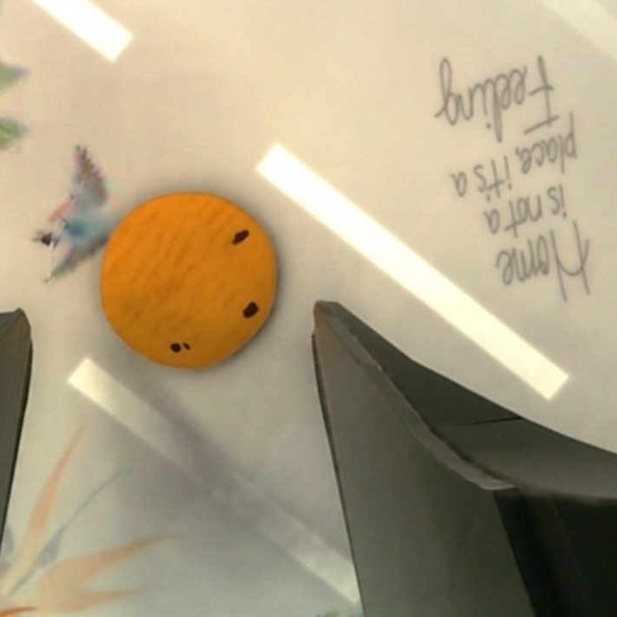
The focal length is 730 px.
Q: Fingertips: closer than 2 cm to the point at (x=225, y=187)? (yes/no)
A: No.
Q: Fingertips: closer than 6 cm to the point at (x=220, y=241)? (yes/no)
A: Yes.
